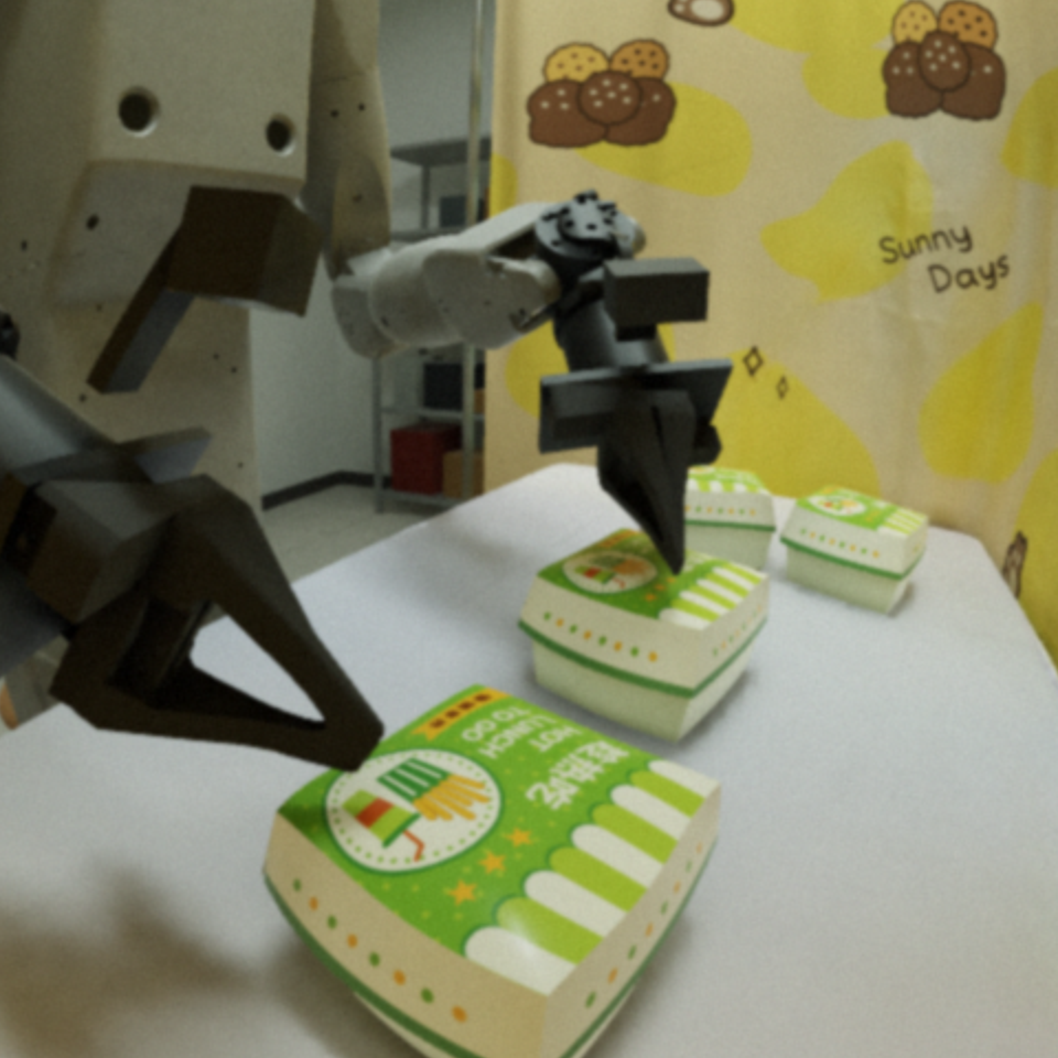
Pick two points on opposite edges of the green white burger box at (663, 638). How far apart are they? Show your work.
Real size ≈ 13.2 cm
Endpoints: (529, 594), (744, 666)
Size in pixels = √((744 − 529)² + (666 − 594)²) = 227 px
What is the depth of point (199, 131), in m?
0.32
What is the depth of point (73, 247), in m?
0.30
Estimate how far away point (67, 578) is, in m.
0.12
